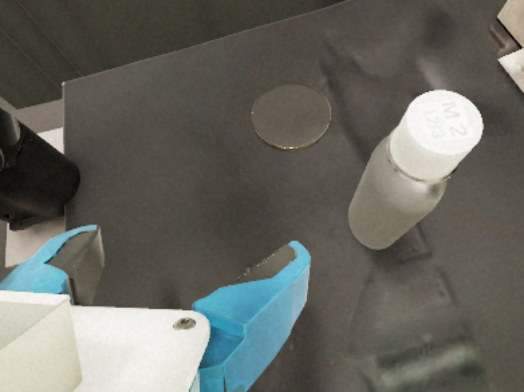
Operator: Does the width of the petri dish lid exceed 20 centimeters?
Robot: No.
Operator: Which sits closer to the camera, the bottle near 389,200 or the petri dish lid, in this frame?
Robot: It's the bottle.
